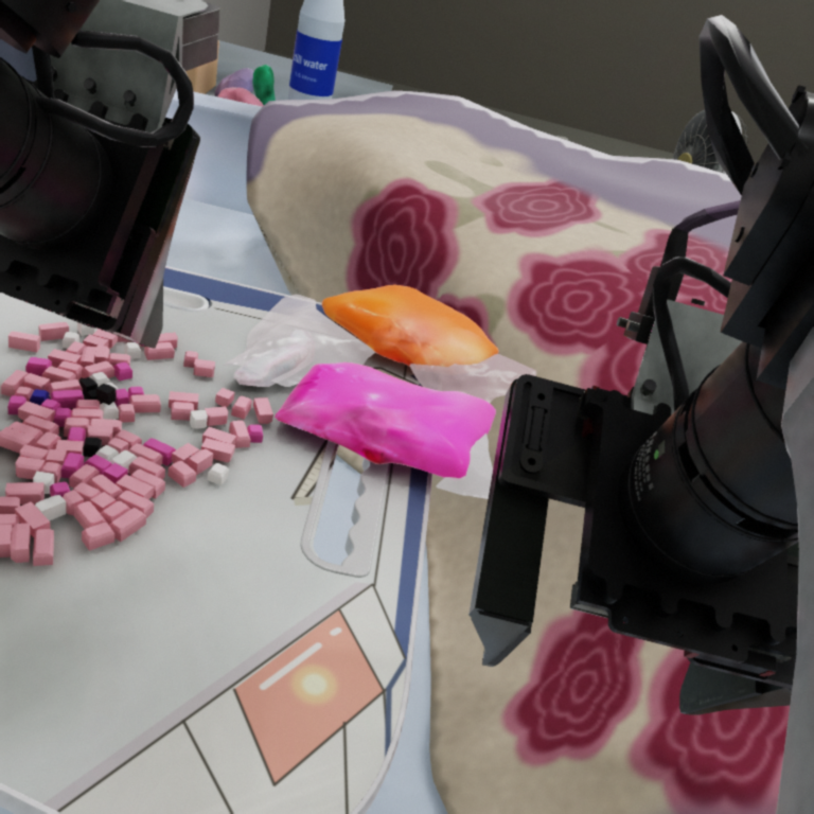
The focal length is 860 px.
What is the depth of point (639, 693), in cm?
62.8
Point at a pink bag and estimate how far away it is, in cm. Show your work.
Position in the image: (379, 427)
Edges: (291, 392), (488, 451)
Span in pixels = sqrt((488 - 291)^2 + (451 - 392)^2) = 206 px
Real span: about 12.1 cm
Depth = focal length * real span / span in pixels = 860 * 12.1 / 206 = 50.5 cm
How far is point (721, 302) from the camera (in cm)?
93.3
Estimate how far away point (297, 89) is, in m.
1.439
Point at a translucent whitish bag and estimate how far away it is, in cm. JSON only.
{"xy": [301, 347], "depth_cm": 54.8}
